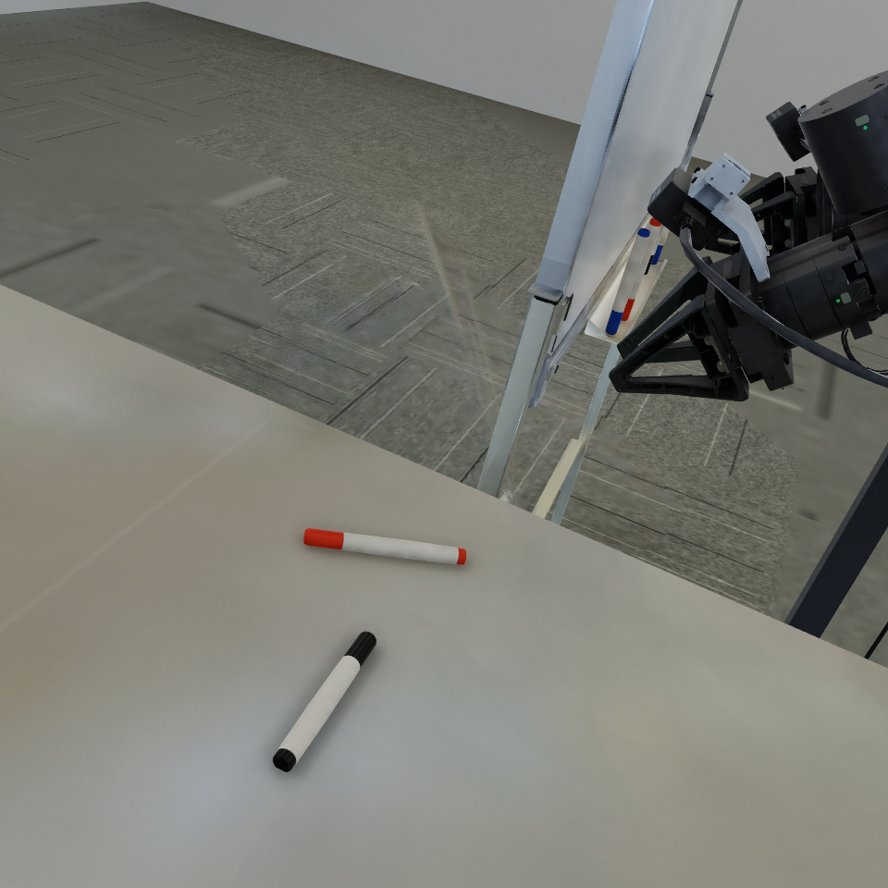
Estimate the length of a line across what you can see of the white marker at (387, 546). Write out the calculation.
Physical size ≈ 7.6 cm
Edges: (343, 541), (466, 556)
Size in the image = √((466 - 343)² + (556 - 541)²) = 124 px
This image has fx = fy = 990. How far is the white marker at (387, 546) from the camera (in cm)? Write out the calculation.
Depth = focal length · physical size / size in the image = 990 · 7.6 / 124 = 60.7 cm
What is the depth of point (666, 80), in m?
0.847
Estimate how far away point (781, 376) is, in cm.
57.4
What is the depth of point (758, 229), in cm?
60.6
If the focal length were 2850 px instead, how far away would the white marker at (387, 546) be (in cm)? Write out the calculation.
Depth = focal length · physical size / size in the image = 2850 · 7.6 / 124 = 174.7 cm
